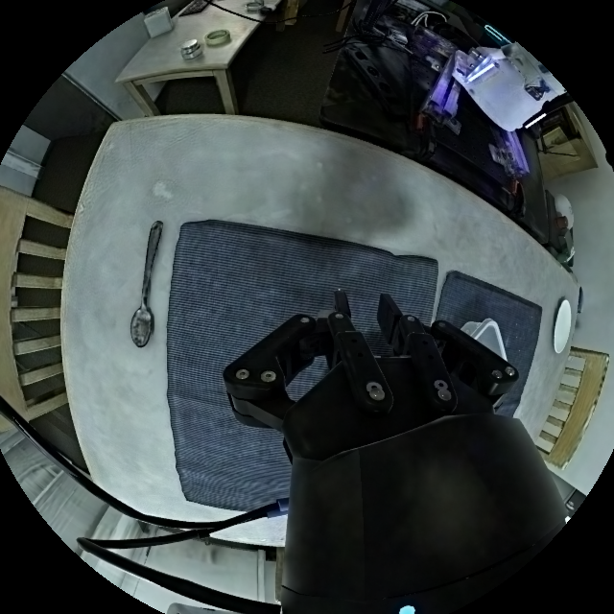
At what distance from the camera does the white plate at (561, 318) appear, in centimeters? Number only. 34
What's the range from the camera to the point at (70, 288), in centimeters? Number only. 22
What's the distance to the silver spoon at (144, 321) from the camera position, in centimeters? Number only. 24
For this image, determine the depth of the point at (300, 360). (Unit: centimeters) Number only. 12
